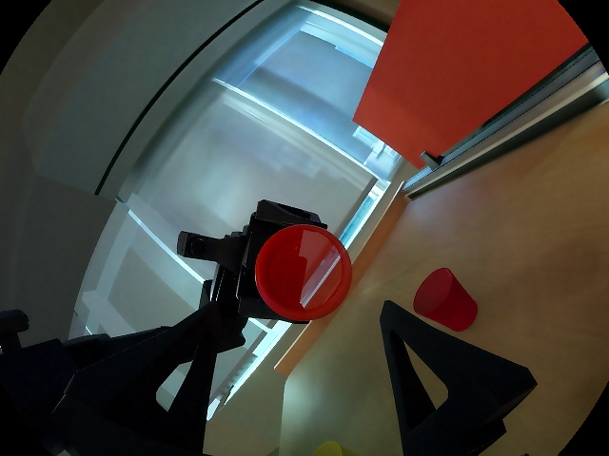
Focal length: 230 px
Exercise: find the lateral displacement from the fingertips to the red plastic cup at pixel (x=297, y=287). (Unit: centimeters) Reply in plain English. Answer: The TCP must translate sideways to align with the red plastic cup at pixel (x=297, y=287), by 0.2 cm to the left.
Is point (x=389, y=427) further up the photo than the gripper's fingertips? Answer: No.
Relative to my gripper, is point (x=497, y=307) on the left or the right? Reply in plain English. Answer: To line up with point (x=497, y=307), the gripper must shift right.
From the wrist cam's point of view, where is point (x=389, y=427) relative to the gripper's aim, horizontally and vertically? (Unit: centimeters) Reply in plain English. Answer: Lining up the fingers on point (x=389, y=427) means moving them 13.0 cm to the right and 29.2 cm down.
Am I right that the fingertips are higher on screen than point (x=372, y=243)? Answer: No.
